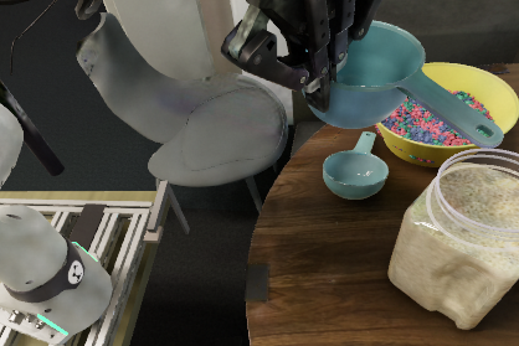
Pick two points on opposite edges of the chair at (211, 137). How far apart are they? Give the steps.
Real size: about 95.3 cm
Edge pixels: (94, 83), (279, 168)
Size in pixels = sqrt((279 - 94)^2 + (168 - 83)^2) = 204 px
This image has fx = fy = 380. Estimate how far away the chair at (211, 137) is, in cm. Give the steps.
Depth = focal length * real size / size in pixels = 380 * 95.3 / 204 = 177.5 cm
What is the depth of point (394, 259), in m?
0.398
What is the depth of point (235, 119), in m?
1.661
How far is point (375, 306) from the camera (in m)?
0.420
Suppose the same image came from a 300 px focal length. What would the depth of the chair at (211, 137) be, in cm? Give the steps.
Depth = focal length * real size / size in pixels = 300 * 95.3 / 204 = 140.1 cm
